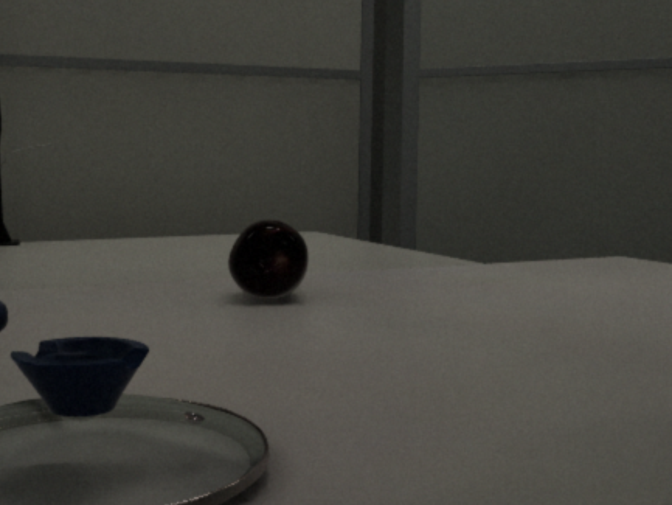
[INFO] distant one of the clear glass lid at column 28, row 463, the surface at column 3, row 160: the surface at column 3, row 160
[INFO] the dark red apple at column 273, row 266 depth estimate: 33.9 inches
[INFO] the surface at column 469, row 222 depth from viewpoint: 70.9 inches
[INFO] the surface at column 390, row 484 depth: 15.5 inches
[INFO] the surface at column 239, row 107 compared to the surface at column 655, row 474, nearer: the surface at column 655, row 474
